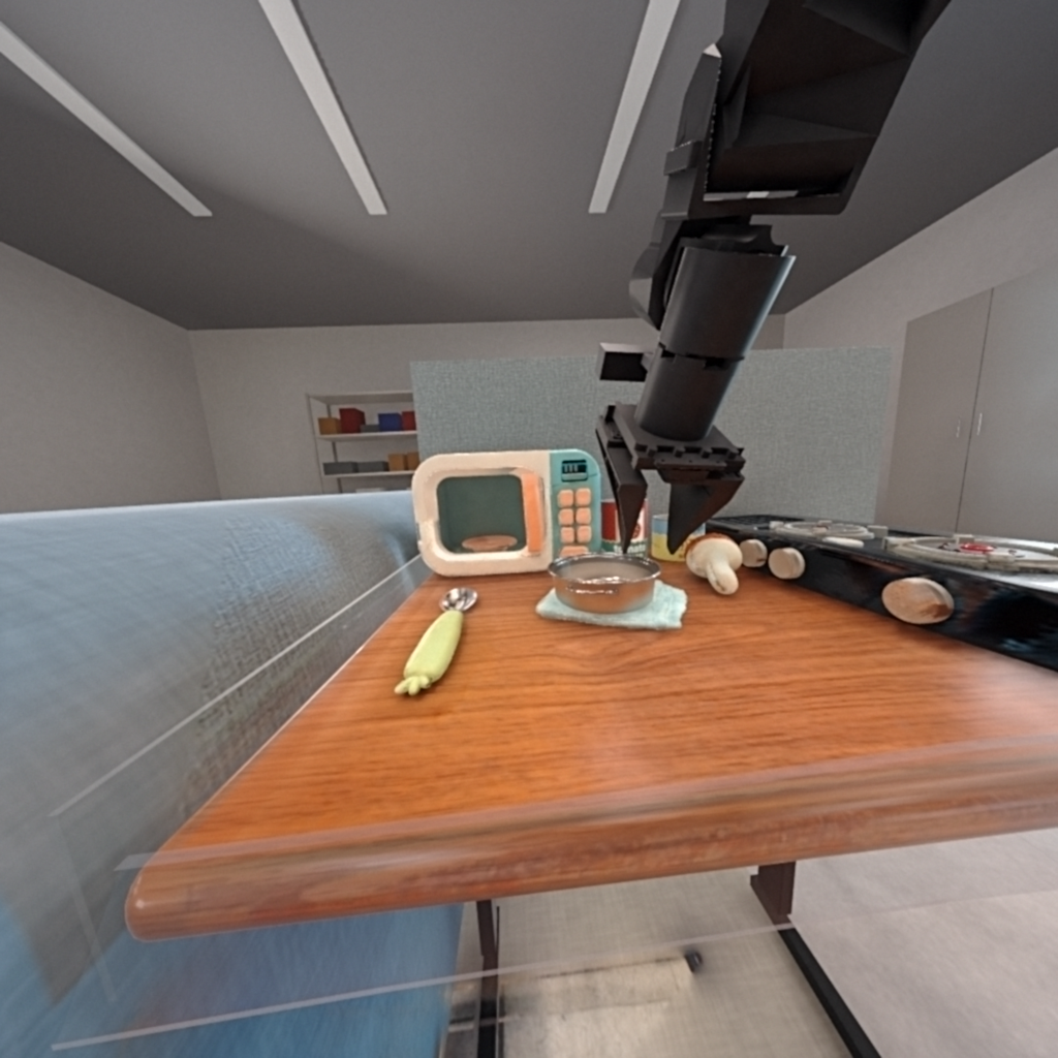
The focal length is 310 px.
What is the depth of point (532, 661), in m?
0.20
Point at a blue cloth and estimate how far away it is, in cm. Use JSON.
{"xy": [663, 612], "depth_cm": 25.3}
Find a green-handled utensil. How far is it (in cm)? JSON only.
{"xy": [433, 646], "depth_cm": 19.8}
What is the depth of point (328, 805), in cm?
11.6
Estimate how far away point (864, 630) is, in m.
0.22
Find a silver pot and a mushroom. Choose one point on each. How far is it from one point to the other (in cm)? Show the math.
Silver pot: pixel (620, 589), depth ≈ 23.9 cm
Mushroom: pixel (710, 564), depth ≈ 31.7 cm
Difference in the image plane ≈ 11.5 cm
Depth difference = 31.7 − 23.9 = 7.8 cm
Distance = √(difference in the image plane² + depth difference²) = √(11.5² + 7.8²) = 13.9 cm
